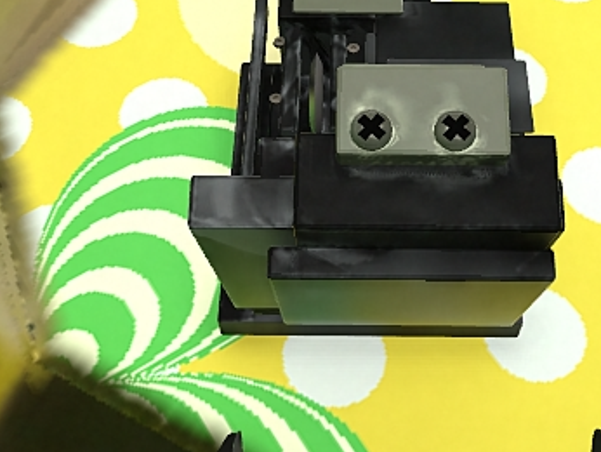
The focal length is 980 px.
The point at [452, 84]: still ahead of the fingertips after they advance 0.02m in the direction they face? yep
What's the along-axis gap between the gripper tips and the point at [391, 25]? To be level with the point at [391, 25], the gripper must still advance 0.145m.
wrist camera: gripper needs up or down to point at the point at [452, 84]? From the wrist cam's viewpoint, getting the tool on the point at [452, 84] means going up.
